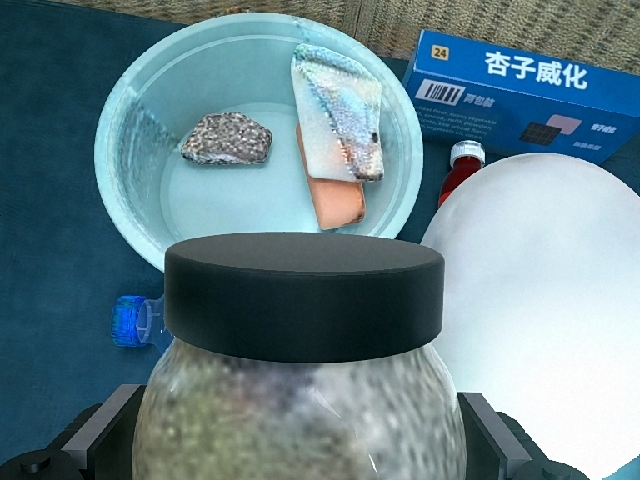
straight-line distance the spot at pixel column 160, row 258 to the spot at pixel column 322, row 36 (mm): 244
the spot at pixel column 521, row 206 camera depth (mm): 237
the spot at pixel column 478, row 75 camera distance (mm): 455
